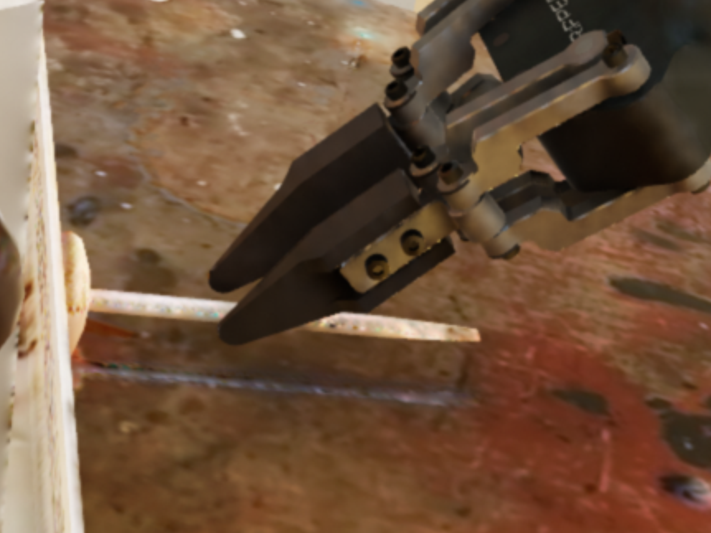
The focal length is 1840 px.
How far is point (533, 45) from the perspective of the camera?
42.5cm

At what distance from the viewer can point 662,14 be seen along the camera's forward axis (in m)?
0.402

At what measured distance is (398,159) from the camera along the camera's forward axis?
17.69 inches

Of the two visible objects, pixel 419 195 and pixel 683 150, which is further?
pixel 419 195

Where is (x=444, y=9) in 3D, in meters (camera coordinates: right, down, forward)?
(0.022, -0.063, 0.451)

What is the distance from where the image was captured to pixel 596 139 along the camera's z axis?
15.69 inches

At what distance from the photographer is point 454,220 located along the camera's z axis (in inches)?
16.17

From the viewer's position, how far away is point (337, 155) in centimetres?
44.7

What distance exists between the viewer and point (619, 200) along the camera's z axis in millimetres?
407

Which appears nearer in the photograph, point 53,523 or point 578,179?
point 53,523

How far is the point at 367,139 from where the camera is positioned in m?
0.445

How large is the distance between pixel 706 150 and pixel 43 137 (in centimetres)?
14.7

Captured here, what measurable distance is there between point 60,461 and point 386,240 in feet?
0.400

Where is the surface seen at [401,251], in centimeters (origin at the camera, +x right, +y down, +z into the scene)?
(1.1, -0.3, 42.3)

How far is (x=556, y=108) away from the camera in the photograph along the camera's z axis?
392mm

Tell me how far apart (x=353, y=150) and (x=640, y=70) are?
0.285ft

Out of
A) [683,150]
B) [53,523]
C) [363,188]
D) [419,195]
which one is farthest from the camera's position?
[363,188]

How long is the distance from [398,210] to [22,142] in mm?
195

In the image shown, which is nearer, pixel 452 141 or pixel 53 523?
pixel 53 523

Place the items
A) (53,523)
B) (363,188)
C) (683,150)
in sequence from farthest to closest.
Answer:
(363,188) → (683,150) → (53,523)

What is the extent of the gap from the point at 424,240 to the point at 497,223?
0.020 m

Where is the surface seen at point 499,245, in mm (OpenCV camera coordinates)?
(32, -5, 413)

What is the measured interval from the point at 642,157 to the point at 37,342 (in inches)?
5.29
